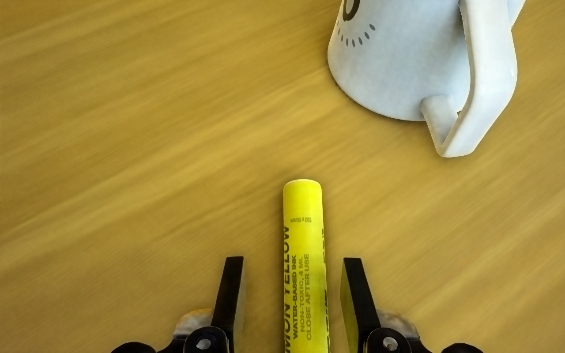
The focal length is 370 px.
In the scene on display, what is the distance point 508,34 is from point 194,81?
0.162 metres

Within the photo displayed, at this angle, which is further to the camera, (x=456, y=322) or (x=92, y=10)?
(x=92, y=10)

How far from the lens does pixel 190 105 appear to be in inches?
8.41

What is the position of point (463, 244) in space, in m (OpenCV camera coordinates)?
(0.086, 0.032, 0.174)

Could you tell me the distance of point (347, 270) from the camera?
137 mm

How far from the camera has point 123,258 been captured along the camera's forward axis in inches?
6.75

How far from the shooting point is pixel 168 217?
7.12 inches

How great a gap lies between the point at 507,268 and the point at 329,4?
0.196 metres

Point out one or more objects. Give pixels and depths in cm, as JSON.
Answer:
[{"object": "yellow marker", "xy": [304, 296], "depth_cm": 14.5}]

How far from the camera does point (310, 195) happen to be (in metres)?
0.166

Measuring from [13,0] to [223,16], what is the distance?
0.149 meters

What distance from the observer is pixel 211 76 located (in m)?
0.224

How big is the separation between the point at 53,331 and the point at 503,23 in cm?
22.3

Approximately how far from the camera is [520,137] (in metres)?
0.203

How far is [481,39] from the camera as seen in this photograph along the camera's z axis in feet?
0.467

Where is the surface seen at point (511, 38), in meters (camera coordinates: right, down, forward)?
(0.089, -0.054, 0.144)

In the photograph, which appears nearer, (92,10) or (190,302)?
(190,302)
